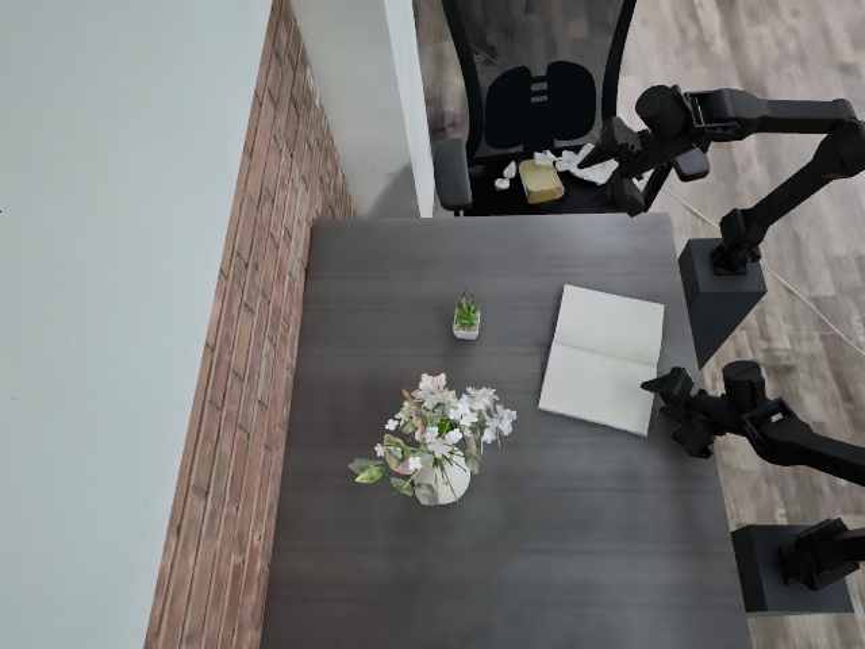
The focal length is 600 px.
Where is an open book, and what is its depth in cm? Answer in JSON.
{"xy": [614, 354], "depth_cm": 122.8}
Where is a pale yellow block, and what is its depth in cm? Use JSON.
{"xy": [537, 187], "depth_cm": 179.0}
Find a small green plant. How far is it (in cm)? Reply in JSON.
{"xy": [461, 330], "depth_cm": 123.9}
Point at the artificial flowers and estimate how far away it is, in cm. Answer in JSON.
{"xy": [461, 430], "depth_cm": 90.7}
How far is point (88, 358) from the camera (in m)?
0.375
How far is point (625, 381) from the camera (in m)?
1.187
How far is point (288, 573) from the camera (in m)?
1.083
